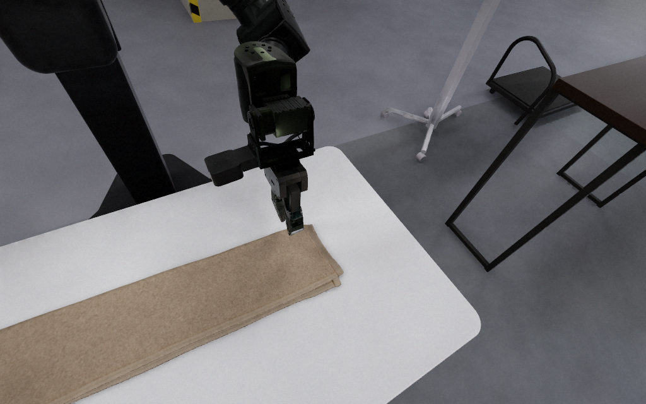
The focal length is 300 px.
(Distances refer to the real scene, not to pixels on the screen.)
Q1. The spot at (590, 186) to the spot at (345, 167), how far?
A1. 91.1 cm

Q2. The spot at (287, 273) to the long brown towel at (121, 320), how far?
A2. 30.9 cm

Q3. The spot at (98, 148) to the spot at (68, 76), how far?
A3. 127.6 cm

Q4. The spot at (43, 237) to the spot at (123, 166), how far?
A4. 46.5 cm

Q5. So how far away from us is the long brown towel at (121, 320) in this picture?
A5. 53.6 cm

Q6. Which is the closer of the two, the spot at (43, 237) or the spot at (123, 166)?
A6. the spot at (43, 237)

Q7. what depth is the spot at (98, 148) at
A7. 182.5 cm

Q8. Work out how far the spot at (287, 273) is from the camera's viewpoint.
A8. 62.4 cm

